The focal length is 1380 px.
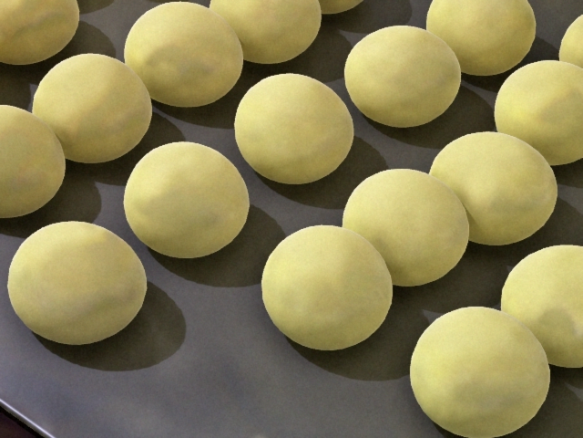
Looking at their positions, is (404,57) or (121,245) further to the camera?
(404,57)

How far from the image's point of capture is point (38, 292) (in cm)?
33.5

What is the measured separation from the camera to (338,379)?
346mm

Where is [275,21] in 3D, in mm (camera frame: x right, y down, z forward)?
(-5, -59, 414)

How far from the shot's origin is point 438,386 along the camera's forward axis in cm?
32.5

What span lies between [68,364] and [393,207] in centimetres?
9.2

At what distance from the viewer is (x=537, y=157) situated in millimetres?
377

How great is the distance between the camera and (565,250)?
1.152 feet

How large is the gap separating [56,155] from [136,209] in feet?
0.098

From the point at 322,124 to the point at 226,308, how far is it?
59 mm

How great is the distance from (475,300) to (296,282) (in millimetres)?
56

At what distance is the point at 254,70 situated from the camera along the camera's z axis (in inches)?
16.80

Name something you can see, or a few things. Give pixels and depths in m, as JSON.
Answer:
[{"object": "dough ball", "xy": [506, 188], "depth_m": 0.368}]

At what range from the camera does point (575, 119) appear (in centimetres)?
39.2

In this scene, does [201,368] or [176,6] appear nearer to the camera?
[201,368]

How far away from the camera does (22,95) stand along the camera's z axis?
1.347 feet

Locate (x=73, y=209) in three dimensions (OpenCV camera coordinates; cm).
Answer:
(-6.0, -0.3, 38.0)

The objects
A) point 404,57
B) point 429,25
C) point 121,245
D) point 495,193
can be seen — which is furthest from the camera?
point 429,25
